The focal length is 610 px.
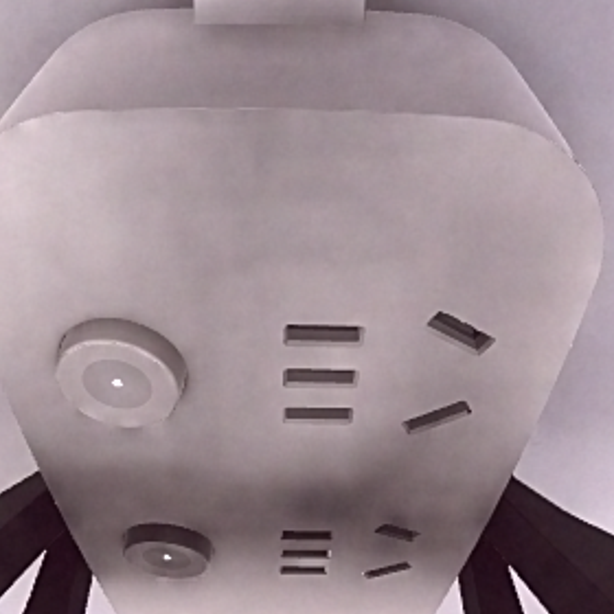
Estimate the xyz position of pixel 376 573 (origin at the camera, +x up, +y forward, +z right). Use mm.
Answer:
(-47, 100, 12)

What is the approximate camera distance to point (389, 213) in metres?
0.053

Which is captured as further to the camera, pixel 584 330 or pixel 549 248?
pixel 584 330

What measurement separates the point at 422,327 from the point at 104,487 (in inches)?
1.99

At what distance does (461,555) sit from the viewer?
9.6 cm

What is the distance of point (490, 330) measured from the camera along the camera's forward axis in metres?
0.062

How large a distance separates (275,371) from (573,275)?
0.033 meters

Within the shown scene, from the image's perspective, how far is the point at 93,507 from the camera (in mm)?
85

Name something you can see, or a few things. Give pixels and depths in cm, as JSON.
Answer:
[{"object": "white power strip", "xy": [270, 288], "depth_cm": 5.8}]

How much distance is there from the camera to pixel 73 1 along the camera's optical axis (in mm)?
69

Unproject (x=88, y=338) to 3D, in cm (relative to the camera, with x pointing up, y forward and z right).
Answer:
(-0.3, 6.0, -2.2)

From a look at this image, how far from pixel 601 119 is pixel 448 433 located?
0.050 meters

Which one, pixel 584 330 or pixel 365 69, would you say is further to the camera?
pixel 584 330

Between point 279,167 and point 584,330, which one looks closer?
point 279,167

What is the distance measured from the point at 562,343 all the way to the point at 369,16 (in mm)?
43

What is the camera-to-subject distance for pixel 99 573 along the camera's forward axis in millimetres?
101

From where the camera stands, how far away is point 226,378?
2.61 inches

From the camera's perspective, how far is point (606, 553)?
65 mm
